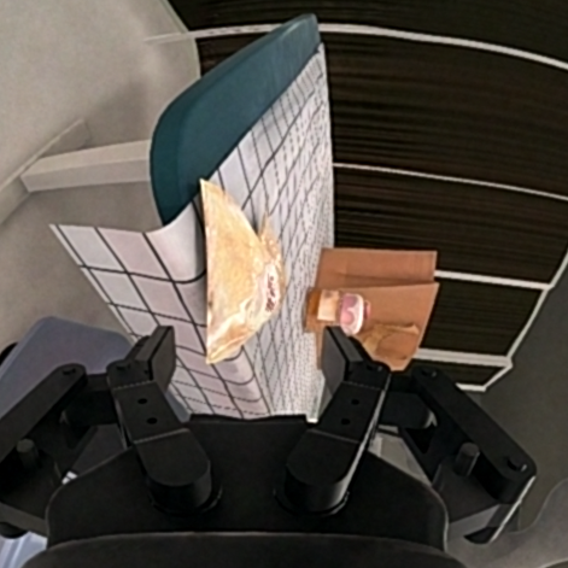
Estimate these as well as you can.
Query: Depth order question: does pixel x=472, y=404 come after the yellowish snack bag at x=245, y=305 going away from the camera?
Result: no
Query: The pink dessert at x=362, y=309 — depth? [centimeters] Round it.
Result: The camera is 59 centimeters from the pink dessert at x=362, y=309.
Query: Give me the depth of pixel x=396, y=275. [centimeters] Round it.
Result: I'd estimate 74 centimeters.
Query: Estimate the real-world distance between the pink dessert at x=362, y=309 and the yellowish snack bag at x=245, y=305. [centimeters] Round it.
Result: My estimate is 41 centimeters.
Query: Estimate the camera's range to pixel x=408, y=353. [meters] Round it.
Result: It's roughly 0.86 meters from the lens.
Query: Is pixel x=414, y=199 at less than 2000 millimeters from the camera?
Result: yes
